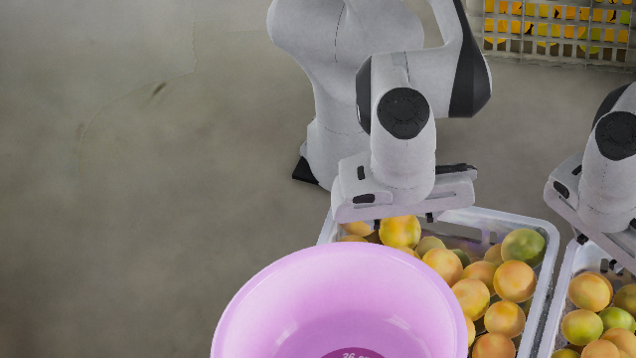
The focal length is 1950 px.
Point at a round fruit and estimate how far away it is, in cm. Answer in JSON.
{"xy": [504, 319], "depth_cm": 283.6}
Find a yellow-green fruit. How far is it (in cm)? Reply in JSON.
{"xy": [589, 325], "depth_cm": 284.6}
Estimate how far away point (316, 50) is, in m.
3.110
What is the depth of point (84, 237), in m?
3.319
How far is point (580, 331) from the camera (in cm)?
284.4
